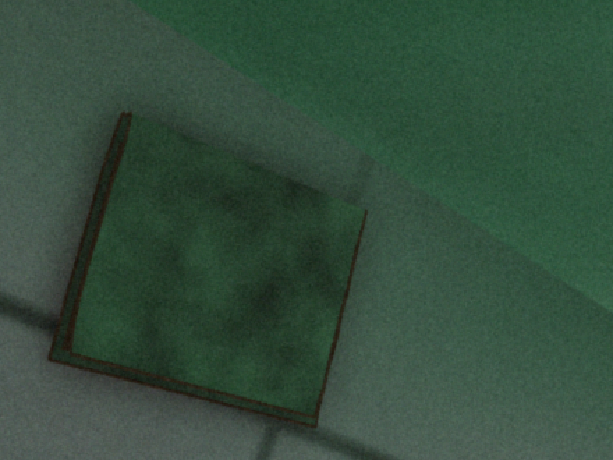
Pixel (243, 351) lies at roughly 0.229 meters from the camera.
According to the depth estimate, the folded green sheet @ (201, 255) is 0.223 meters from the camera.
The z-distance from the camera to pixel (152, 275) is 0.216 meters.
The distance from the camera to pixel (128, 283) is 0.213 meters.
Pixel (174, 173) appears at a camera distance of 0.219 meters.
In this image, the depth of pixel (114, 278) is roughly 0.211 meters.
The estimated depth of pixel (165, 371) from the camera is 0.216 meters.
